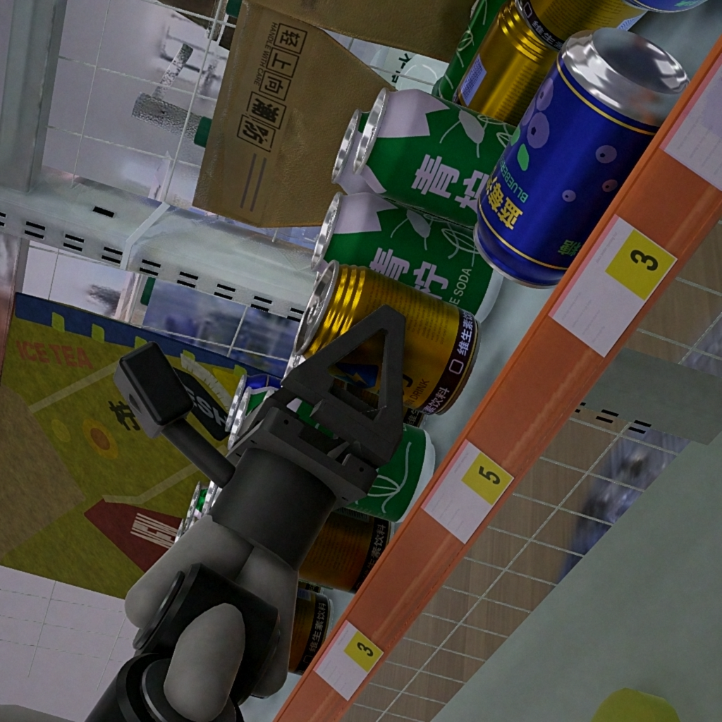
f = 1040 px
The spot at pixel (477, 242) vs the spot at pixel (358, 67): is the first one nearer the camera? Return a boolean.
true

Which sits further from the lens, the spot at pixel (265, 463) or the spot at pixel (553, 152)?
The spot at pixel (265, 463) is deeper.

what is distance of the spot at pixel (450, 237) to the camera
It's roughly 25.8 in from the lens.

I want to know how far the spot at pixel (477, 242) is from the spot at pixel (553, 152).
roughly 2.9 in

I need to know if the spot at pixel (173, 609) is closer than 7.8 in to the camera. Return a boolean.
false

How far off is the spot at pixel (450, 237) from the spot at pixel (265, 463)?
Straight line: 8.1 in.

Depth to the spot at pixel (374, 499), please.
The camera is 26.2 in from the spot at pixel (374, 499).

